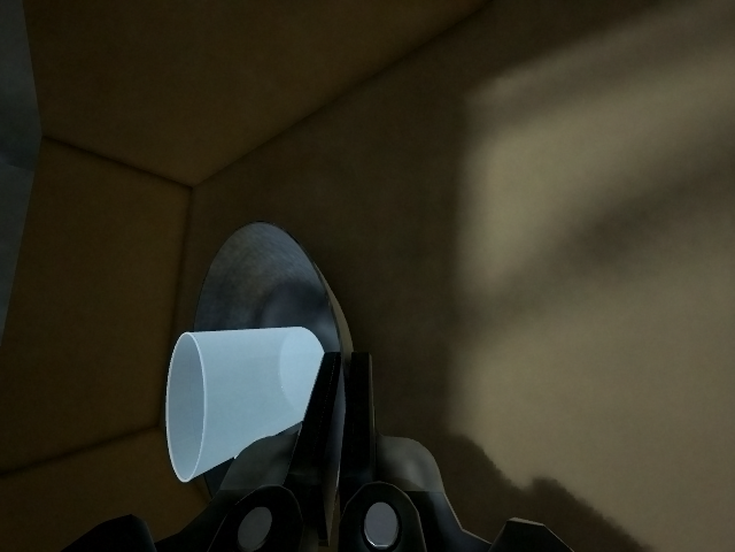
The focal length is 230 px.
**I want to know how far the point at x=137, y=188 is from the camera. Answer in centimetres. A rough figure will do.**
26

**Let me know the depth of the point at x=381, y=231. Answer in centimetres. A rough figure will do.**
11

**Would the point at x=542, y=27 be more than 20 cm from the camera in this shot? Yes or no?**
No

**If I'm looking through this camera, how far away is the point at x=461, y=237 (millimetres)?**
88

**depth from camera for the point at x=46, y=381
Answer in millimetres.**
213

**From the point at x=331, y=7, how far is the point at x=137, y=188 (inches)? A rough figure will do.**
12

